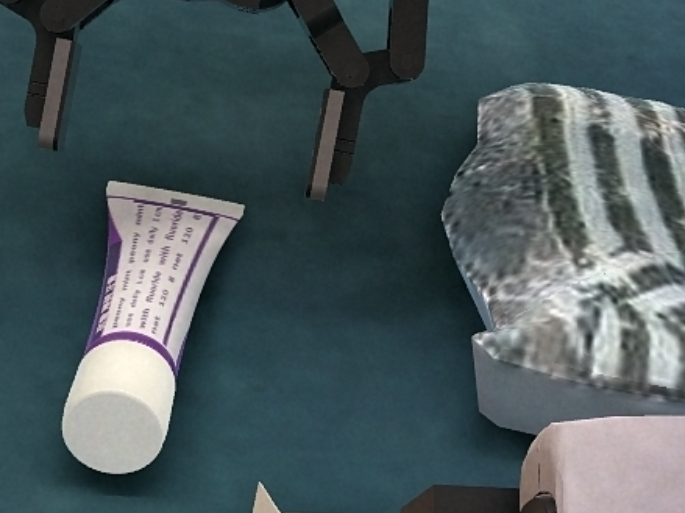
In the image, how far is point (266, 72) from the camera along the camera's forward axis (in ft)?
2.683

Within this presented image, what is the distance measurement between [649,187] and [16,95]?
0.250 meters

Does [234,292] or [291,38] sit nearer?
[234,292]

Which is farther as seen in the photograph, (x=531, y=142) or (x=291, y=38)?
(x=291, y=38)

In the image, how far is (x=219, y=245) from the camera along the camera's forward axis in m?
0.705

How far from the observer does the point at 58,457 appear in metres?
0.615

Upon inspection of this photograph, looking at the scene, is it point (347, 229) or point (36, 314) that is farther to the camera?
point (347, 229)

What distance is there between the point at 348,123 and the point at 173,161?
0.111 m

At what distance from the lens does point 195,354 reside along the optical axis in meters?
0.666

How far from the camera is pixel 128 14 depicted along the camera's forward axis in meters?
0.835

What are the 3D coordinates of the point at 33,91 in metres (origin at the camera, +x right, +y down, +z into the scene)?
(-0.105, -0.056, 0.663)

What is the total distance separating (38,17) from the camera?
66.2cm

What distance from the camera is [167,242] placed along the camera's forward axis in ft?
2.257

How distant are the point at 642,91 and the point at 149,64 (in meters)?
0.218

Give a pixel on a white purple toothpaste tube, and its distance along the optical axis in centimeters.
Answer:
(136,286), 64.9 centimeters

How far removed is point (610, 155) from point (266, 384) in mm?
170

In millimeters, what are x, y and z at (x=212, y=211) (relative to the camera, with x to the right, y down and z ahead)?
(-48, -17, 728)

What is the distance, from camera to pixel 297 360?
673mm
